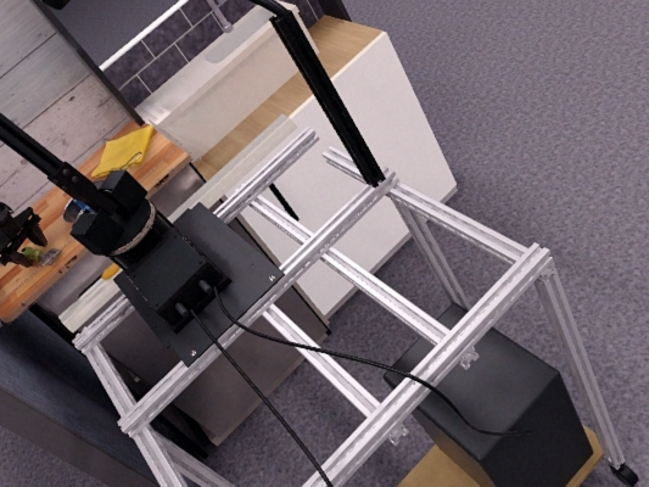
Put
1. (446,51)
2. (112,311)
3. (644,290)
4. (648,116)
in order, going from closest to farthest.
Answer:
1. (112,311)
2. (644,290)
3. (648,116)
4. (446,51)

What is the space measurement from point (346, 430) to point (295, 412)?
141 millimetres

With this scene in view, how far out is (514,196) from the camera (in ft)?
5.135

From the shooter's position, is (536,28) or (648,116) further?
(536,28)

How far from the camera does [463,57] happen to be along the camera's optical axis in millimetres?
2004

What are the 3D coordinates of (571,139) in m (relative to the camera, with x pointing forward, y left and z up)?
(1.597, -0.595, 0.251)

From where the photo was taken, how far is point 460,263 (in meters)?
1.512

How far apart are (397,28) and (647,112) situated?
0.991 meters

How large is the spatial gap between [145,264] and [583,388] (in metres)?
0.597

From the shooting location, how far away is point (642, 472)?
3.506 ft

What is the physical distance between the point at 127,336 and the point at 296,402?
0.421 m

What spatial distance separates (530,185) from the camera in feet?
5.132

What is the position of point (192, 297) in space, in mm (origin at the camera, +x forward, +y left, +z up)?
(851, 165, -68)

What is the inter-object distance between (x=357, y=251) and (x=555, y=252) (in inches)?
17.11

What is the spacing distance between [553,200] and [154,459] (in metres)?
1.074

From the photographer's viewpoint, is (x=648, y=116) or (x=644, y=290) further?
(x=648, y=116)

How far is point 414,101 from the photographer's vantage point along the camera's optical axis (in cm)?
145.1

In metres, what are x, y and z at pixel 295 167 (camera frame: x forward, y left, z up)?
(1.347, 0.058, 0.152)

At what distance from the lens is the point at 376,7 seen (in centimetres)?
243.7

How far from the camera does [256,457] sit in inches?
56.53

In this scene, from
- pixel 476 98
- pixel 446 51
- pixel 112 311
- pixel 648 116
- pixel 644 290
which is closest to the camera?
pixel 112 311

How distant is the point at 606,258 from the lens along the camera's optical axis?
1347 millimetres

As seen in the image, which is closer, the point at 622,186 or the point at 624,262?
the point at 624,262
